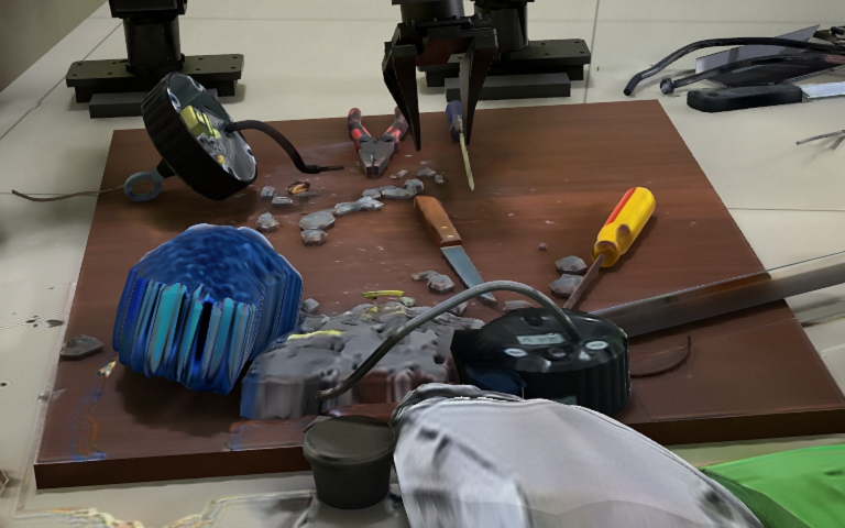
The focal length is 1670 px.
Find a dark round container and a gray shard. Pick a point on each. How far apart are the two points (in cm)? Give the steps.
Dark round container: at (353, 477), depth: about 110.3 cm
Gray shard: at (79, 350), depth: about 128.8 cm
Difference in the image plane: about 23.2 cm
Depth difference = 128.8 - 110.3 = 18.5 cm
Straight-line distance = sqrt(difference in the image plane^2 + depth difference^2) = sqrt(23.2^2 + 18.5^2) = 29.7 cm
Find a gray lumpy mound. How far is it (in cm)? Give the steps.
Pixel: (286, 376)
Edge pixels: (242, 386), (325, 384)
Apparent span = sqrt((325 - 242)^2 + (386 - 384)^2) = 83 px
Actual span: about 6.0 cm
Depth = focal length * actual span / apparent span = 1670 * 6.0 / 83 = 120.7 cm
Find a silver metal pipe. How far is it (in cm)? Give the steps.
Pixel: (738, 290)
Edge pixels: (716, 281), (724, 313)
Apparent span = sqrt((724 - 716)^2 + (313 - 281)^2) = 33 px
Actual span: about 2.6 cm
Depth = focal length * actual span / apparent span = 1670 * 2.6 / 33 = 131.6 cm
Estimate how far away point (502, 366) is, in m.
1.162
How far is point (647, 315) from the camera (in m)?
1.283
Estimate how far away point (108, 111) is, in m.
1.862
